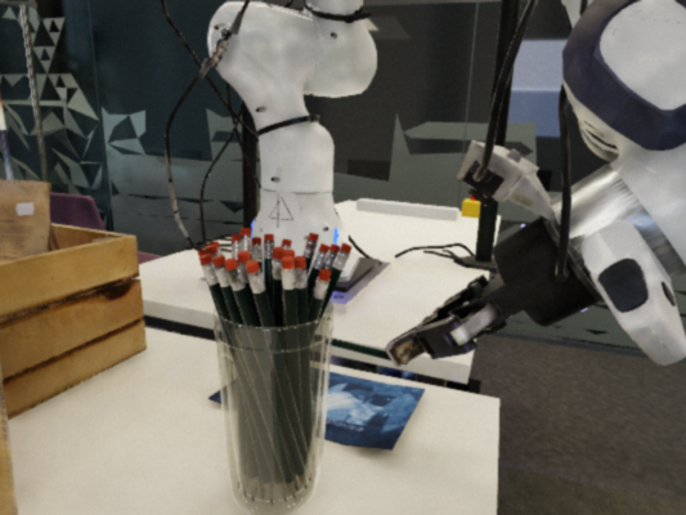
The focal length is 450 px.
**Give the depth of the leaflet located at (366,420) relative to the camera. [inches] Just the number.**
16.2

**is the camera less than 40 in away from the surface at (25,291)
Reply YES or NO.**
YES

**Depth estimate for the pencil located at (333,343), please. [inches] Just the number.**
16.9

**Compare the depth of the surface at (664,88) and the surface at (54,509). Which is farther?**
surface at (54,509)

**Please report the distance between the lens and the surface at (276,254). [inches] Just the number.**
10.1

